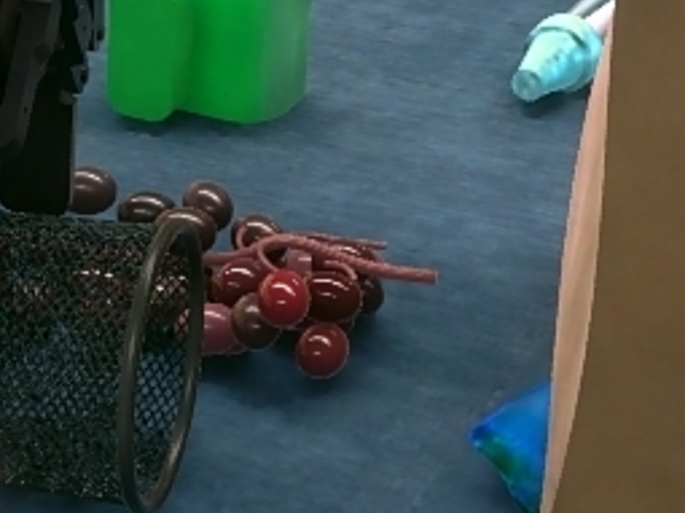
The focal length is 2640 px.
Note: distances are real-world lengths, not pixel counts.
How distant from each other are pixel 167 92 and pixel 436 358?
193 millimetres

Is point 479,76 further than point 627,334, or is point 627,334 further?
point 479,76

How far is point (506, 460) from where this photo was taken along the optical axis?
79.2cm

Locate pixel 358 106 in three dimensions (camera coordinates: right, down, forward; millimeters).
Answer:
(6, -60, 1047)

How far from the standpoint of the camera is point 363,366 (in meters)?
0.862

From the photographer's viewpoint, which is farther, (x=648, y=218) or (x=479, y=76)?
(x=479, y=76)

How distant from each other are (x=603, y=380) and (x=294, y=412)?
14.1cm

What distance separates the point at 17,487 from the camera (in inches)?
30.03

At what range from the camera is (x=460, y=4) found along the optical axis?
1152 millimetres

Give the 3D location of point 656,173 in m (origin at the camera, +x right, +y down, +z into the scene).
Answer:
(0.083, -0.022, 0.697)

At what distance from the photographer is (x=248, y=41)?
3.307 ft

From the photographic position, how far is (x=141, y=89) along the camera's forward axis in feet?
3.316

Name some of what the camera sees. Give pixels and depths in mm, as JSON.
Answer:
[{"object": "green block", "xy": [237, 57], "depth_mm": 1011}, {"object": "dark red grapes", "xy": [261, 288], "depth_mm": 830}]

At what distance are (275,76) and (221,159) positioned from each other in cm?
4.6

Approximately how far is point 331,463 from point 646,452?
115 millimetres

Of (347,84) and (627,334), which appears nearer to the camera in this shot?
(627,334)

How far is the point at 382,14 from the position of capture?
113.4 centimetres

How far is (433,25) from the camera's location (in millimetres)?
1128
